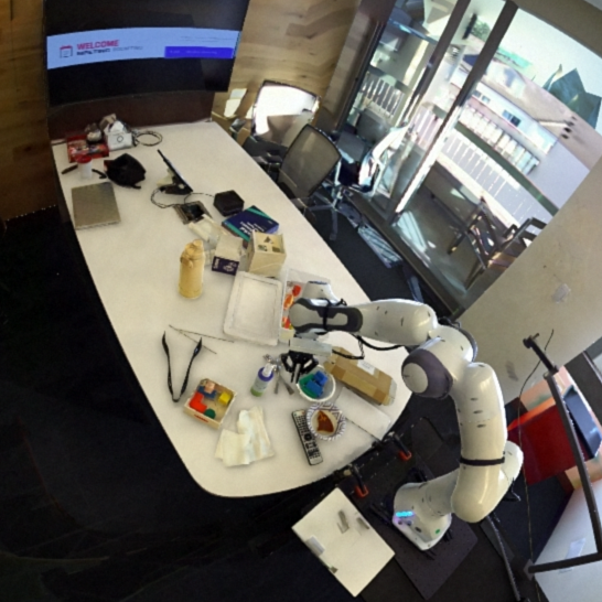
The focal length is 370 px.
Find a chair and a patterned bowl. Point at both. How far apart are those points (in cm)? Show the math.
Chair: at (347, 160), depth ≈ 252.6 cm
Patterned bowl: at (332, 414), depth ≈ 131.2 cm
Gap across the image ≈ 161.5 cm
Depth gap = 252.6 - 131.2 = 121.4 cm
Total distance = sqrt(gap across the image^2 + depth gap^2) = sqrt(161.5^2 + 121.4^2) = 202.0 cm
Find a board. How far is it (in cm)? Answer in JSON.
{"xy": [344, 533], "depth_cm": 91.7}
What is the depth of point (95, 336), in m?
2.061
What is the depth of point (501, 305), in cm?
202.4
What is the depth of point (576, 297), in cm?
155.7
